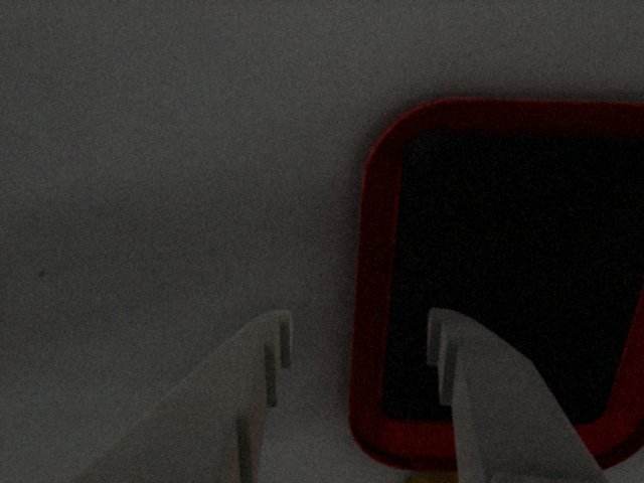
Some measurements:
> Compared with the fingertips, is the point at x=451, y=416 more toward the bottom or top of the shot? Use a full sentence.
The point at x=451, y=416 is nearer the bottom of the shot than the fingertips.
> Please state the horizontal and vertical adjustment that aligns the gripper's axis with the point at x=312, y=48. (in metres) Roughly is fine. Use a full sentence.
Move the gripper 0.01 metres to the left and 0.05 metres up.
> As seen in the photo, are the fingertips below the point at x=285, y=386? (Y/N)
N.
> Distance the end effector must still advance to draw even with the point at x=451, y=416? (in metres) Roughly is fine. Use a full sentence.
Projected onto the approach axis, the distance from the fingertips to the point at x=451, y=416 comes to 0.03 metres.
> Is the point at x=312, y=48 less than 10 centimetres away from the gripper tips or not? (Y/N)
Y
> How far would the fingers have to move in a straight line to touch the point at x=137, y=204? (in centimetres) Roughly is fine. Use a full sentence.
The distance from the fingertips to the point at x=137, y=204 is 7 centimetres.
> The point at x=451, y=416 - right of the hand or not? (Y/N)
Y
